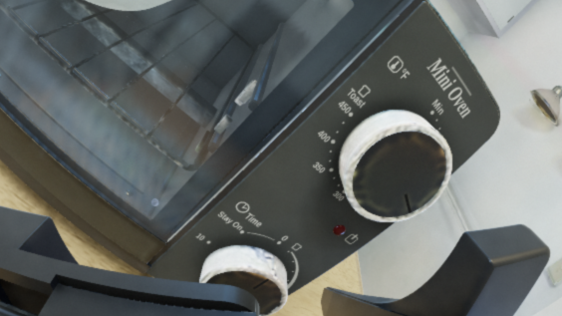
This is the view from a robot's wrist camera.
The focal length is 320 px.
Q: In 3D, how far are the fingertips from point 153,271, in centimetres? Just the number.
A: 5.5
Q: does point 303,225 fall within 10 centimetres of gripper tips
A: Yes
